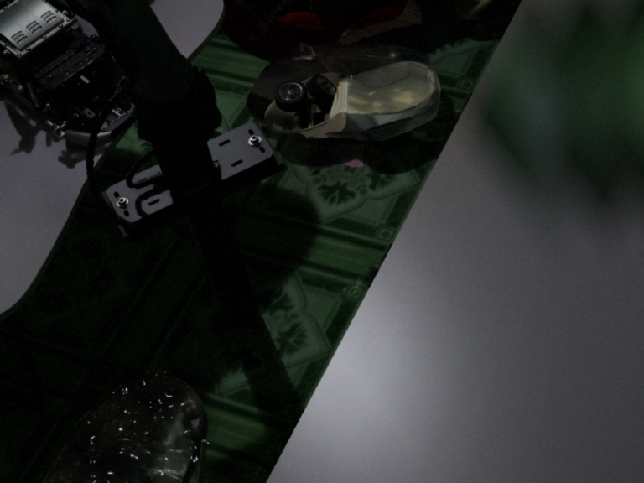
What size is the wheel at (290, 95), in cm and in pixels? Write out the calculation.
Real size ≈ 5.1 cm
Endpoints: (290, 79), (290, 112)
Apparent size = 112 - 79 = 33 px
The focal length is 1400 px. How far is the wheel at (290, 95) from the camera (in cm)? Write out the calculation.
Depth = focal length * real size / apparent size = 1400 * 5.1 / 33 = 216.4 cm
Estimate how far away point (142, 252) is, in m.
1.994
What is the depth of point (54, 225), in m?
1.696
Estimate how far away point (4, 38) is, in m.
1.820
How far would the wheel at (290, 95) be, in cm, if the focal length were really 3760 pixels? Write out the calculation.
Depth = focal length * real size / apparent size = 3760 * 5.1 / 33 = 581.1 cm
